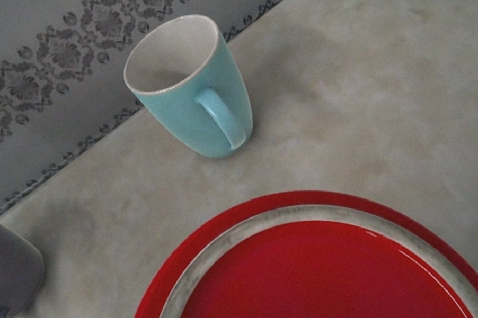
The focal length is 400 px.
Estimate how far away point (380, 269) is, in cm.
8.6
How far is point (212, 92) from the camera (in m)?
0.273
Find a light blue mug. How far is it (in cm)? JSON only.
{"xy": [182, 92], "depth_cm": 28.2}
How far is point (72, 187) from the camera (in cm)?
43.2
